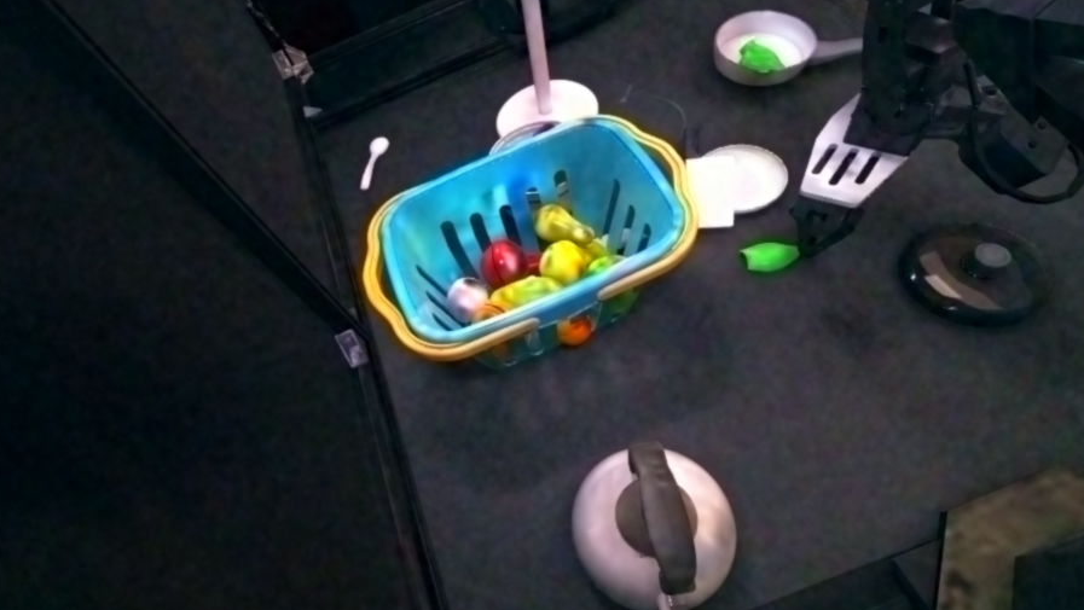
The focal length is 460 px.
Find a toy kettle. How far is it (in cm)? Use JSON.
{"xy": [662, 504], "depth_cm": 27.7}
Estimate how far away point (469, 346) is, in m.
0.348
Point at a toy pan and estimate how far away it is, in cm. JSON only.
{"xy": [795, 52], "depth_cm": 58.5}
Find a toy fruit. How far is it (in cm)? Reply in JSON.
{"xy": [508, 257], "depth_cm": 46.7}
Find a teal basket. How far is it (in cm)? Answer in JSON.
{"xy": [415, 227], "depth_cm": 44.5}
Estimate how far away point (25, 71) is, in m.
0.221
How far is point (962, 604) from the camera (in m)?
0.306
